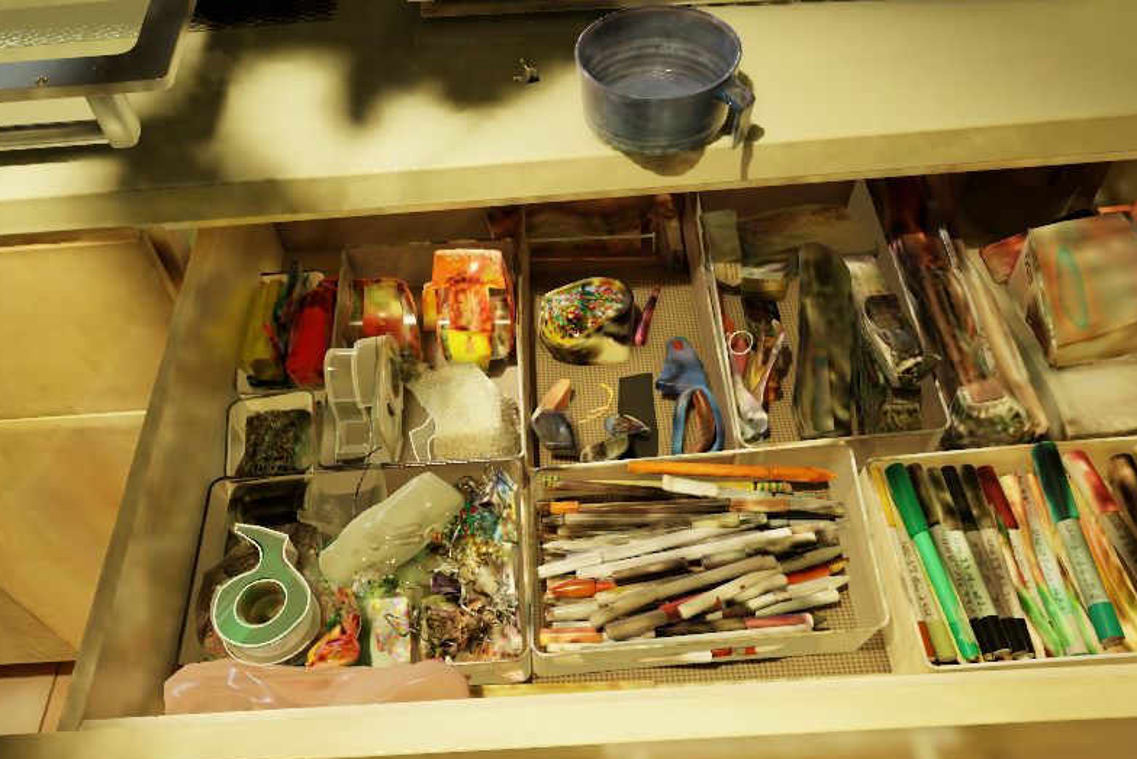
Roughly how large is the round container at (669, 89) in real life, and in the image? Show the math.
Actual span: about 10.1 cm
Edges: (578, 85), (737, 73)
Span in the image = sqrt((737 - 578)^2 + (85 - 73)^2) = 159 px
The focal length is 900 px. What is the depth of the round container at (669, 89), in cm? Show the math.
Depth = focal length * actual span / span in the image = 900 * 10.1 / 159 = 57.2 cm
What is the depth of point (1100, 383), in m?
0.67
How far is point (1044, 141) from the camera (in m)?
0.61
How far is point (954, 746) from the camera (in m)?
0.44
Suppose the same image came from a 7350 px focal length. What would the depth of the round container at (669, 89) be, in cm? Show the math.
Depth = focal length * actual span / span in the image = 7350 * 10.1 / 159 = 466.9 cm
